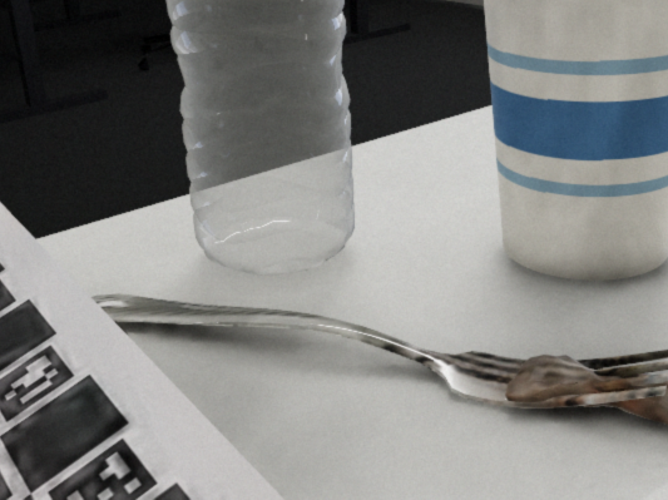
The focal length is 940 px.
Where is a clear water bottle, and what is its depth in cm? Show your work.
Position in the image: (266, 92)
Edge pixels: (183, 139), (350, 130)
Apparent size = √((350 − 183)² + (139 − 130)²) = 167 px
Physical size ≈ 6.3 cm
Distance from the camera = focal length × physical size / apparent size = 940 × 6.3 / 167 = 35.5 cm
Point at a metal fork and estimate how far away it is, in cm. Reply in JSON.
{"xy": [500, 372], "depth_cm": 28.8}
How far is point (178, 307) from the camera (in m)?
0.337
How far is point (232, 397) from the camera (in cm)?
29.2
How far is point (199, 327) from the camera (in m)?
0.334
